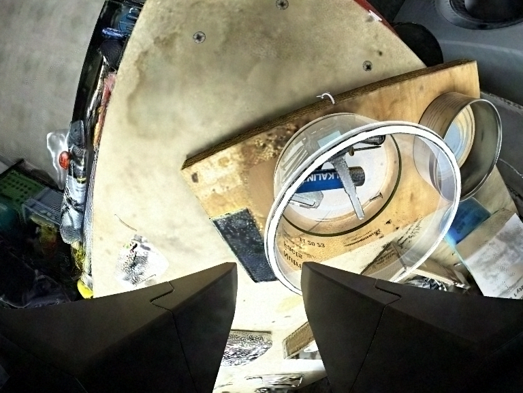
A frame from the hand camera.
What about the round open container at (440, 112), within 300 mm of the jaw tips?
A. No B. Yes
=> B. Yes
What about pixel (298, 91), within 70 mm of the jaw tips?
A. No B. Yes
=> A. No
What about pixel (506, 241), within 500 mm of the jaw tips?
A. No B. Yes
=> B. Yes
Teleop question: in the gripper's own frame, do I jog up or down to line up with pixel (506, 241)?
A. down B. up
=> A. down
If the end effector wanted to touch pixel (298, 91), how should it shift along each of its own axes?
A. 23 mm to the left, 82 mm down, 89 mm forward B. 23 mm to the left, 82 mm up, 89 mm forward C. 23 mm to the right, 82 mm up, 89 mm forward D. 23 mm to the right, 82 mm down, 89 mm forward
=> C. 23 mm to the right, 82 mm up, 89 mm forward
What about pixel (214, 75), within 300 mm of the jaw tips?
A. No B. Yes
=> B. Yes
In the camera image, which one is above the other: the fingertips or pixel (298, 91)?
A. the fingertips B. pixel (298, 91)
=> B. pixel (298, 91)
